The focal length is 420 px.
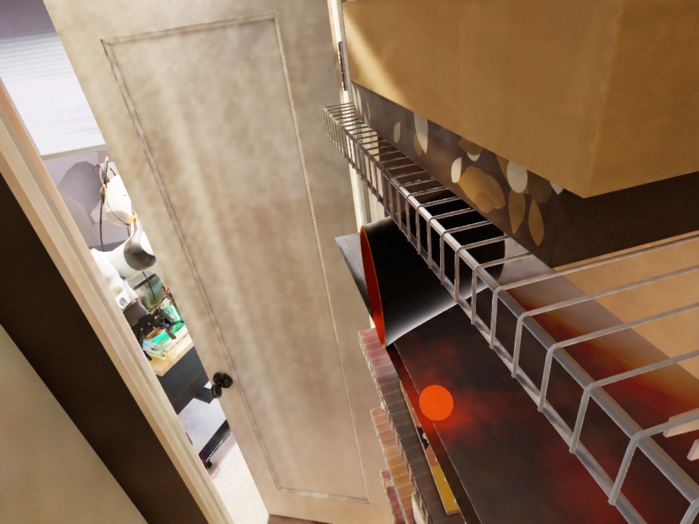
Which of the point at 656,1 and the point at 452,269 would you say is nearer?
the point at 656,1

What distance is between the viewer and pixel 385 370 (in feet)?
2.950

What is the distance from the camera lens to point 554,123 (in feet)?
0.631

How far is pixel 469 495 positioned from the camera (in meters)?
0.411

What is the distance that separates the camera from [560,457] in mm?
431

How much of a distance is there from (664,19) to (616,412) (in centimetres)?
15.1

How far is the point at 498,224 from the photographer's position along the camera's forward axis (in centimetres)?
29.5

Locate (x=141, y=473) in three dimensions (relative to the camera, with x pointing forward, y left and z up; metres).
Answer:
(1.094, 0.544, -0.553)

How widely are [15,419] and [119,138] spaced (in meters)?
0.629

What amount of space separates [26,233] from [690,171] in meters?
0.905

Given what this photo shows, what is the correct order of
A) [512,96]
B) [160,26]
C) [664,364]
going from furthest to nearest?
[160,26] → [512,96] → [664,364]

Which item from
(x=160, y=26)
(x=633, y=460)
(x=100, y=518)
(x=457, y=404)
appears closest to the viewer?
(x=633, y=460)

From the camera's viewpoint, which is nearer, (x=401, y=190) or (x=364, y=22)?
(x=401, y=190)

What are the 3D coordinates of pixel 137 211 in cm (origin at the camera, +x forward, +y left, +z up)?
(110.1, 55.8, 13.2)

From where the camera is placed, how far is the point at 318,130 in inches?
34.77

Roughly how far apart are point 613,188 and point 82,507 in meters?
1.171

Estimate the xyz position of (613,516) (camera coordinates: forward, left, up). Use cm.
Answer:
(37.9, -23.9, -23.0)

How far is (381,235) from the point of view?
1.736ft

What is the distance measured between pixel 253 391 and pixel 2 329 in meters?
0.785

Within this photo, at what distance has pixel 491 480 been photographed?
1.377ft

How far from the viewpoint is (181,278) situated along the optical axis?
119.9cm

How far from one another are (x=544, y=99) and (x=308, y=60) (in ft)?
2.341
